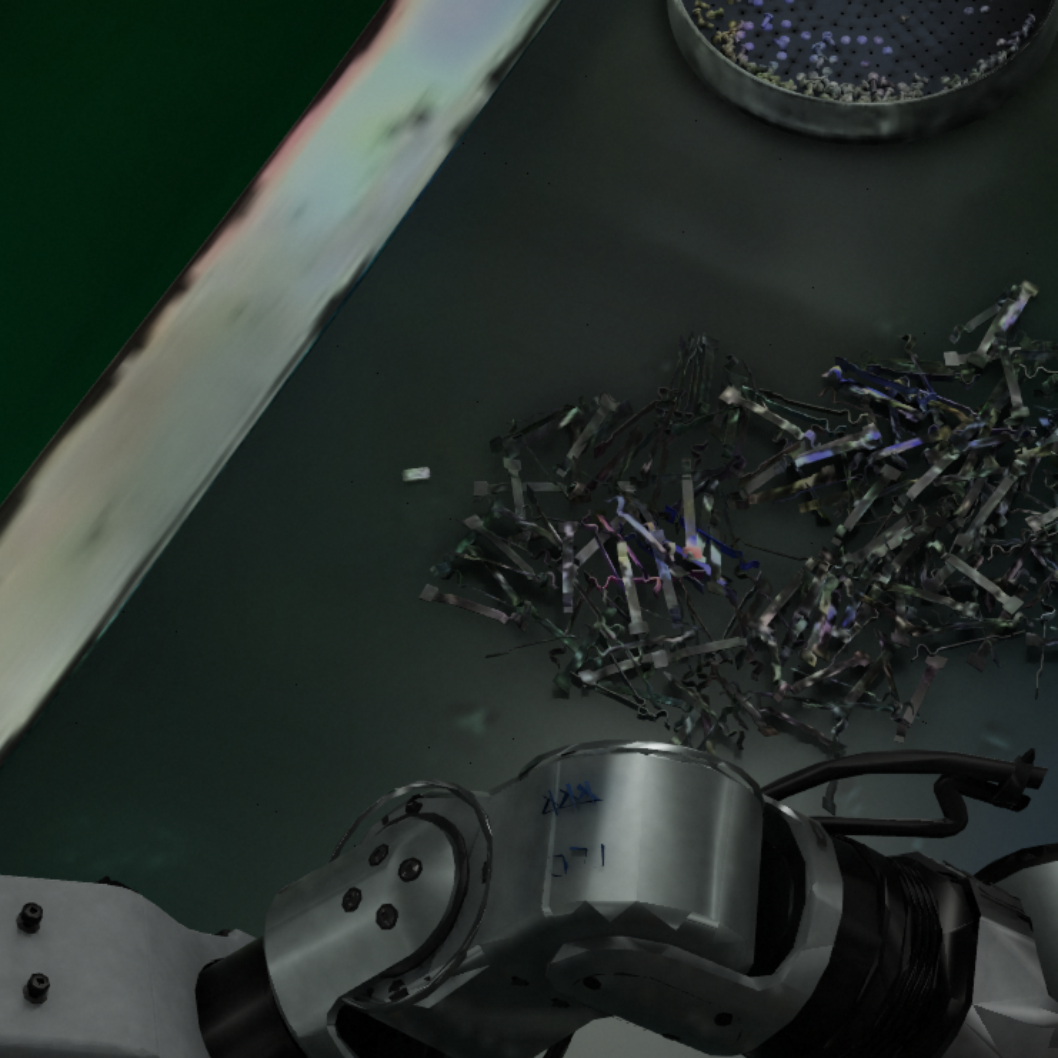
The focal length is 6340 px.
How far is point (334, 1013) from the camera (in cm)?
146.1
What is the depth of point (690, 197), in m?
1.88
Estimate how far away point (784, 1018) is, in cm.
143.5
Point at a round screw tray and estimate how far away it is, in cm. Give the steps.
Pixel: (940, 52)
Endpoints: (694, 72), (1036, 72)
Apparent span = 1036 − 694 = 342 px
Actual span ≈ 10.2 cm
Distance from the camera = focal length × actual span ÷ apparent span = 6340 × 10.2 ÷ 342 = 189.1 cm
